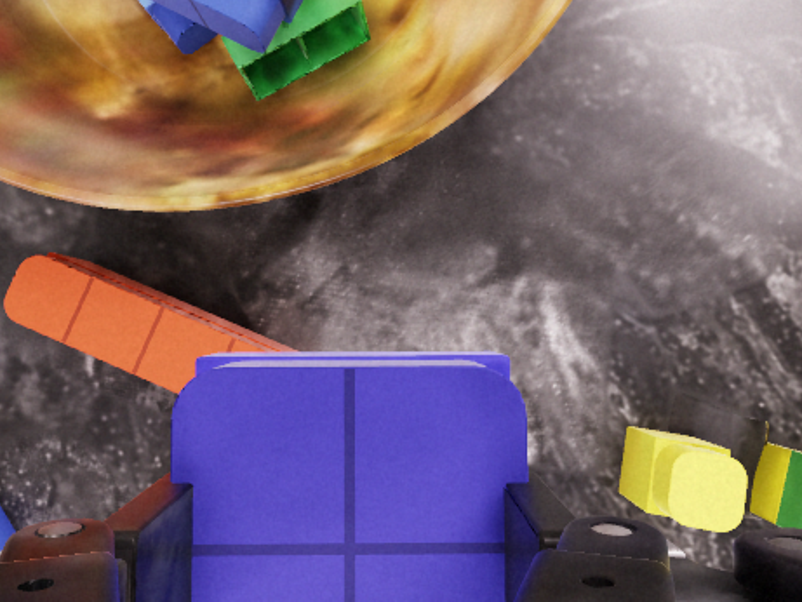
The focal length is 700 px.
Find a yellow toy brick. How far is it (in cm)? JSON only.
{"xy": [773, 488], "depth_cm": 28.9}
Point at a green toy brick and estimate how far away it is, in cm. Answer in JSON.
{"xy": [320, 30], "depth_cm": 33.9}
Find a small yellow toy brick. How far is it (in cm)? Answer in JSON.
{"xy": [681, 477], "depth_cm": 26.7}
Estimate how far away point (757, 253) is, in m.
0.330
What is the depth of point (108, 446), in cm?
33.1
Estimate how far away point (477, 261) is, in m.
0.334
